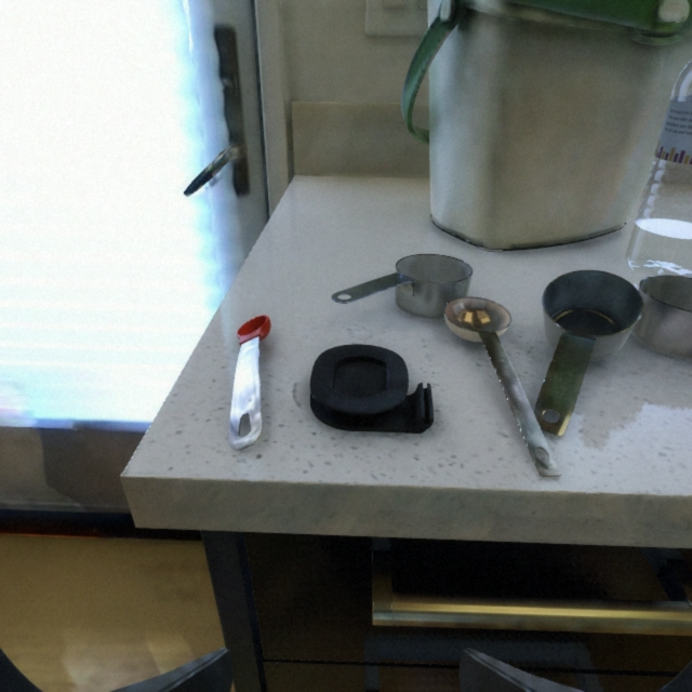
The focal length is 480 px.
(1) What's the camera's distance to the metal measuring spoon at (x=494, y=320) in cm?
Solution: 33.1 cm
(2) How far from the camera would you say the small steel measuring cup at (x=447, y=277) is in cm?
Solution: 38.3 cm
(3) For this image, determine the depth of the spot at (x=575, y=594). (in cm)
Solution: 28.4 cm
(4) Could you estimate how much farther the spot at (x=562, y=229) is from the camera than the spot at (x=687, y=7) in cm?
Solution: 10.1 cm
